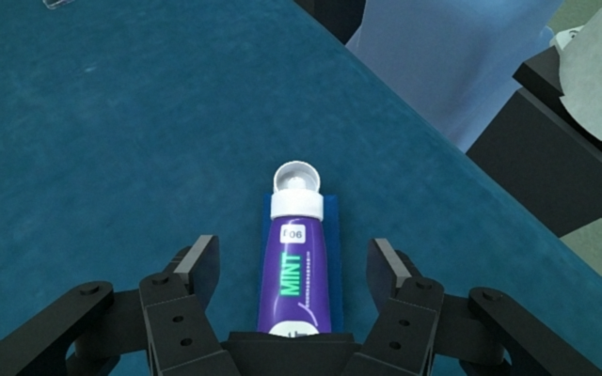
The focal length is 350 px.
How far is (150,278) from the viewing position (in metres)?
0.11

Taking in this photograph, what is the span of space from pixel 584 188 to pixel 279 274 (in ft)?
1.05

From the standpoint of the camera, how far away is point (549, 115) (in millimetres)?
332

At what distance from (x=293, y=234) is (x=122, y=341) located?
0.356 ft

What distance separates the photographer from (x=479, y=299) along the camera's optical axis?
3.97 inches

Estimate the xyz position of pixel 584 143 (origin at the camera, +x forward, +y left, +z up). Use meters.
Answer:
(0.317, -0.261, 0.041)

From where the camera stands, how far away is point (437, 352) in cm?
10.5

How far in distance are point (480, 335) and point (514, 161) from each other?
351 mm

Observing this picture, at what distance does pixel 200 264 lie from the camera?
123 mm

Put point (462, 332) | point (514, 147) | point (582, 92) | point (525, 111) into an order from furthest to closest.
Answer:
1. point (514, 147)
2. point (525, 111)
3. point (582, 92)
4. point (462, 332)

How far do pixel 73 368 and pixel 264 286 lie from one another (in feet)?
0.36

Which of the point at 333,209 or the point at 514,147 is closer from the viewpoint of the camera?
the point at 333,209

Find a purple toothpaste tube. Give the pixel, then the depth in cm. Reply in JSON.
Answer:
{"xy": [288, 243], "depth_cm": 19.5}

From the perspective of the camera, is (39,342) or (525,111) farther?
(525,111)

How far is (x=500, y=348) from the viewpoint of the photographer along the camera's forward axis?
10.0 cm

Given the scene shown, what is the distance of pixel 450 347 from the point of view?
104mm

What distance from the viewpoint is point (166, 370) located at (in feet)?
0.20

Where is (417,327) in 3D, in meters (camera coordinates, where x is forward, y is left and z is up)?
(0.079, -0.027, -0.032)
